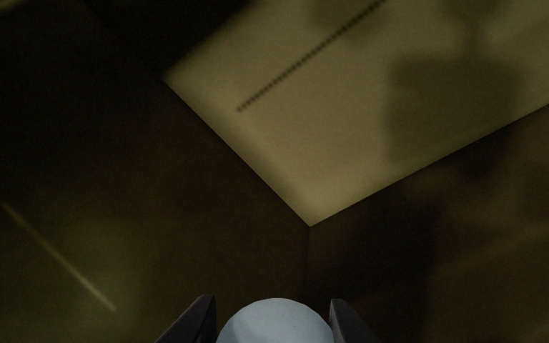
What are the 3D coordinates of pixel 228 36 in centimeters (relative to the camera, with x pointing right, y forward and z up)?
(-4.0, 44.9, 11.6)

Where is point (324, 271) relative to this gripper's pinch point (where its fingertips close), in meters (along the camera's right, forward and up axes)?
(0.045, 0.359, -0.058)

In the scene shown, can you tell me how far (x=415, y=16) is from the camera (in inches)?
16.70

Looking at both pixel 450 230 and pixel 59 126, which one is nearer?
pixel 59 126

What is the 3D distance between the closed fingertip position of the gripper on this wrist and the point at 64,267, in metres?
0.205

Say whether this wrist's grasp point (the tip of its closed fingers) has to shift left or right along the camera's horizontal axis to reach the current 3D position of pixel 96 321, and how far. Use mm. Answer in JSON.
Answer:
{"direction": "left", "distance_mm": 95}

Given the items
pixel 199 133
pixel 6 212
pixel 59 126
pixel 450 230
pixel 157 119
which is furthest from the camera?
pixel 199 133

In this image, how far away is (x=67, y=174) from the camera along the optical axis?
32.1 centimetres

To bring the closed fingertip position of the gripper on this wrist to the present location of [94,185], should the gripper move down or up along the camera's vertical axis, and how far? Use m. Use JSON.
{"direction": "up", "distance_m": 0.023}

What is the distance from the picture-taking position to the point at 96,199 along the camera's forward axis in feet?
1.076

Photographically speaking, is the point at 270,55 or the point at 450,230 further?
the point at 270,55

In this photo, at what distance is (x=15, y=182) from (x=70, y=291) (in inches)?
2.67

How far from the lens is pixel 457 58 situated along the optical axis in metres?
0.439

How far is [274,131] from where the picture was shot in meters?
0.492

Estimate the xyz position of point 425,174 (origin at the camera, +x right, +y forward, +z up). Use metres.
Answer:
(0.140, 0.484, -0.003)

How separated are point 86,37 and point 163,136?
0.100 meters

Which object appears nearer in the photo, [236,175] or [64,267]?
[64,267]

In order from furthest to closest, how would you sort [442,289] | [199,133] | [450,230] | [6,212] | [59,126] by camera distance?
[199,133] → [450,230] → [442,289] → [59,126] → [6,212]

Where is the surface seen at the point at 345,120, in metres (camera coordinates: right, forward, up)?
(0.065, 0.478, 0.047)

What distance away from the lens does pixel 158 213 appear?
1.206 ft

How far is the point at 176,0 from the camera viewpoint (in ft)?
1.436

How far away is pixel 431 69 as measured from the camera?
1.462 ft

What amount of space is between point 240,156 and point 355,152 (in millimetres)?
111

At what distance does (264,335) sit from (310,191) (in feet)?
1.408

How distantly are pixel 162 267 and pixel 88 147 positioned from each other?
3.70 inches

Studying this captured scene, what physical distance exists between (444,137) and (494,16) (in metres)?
0.112

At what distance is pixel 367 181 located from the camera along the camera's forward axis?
0.509m
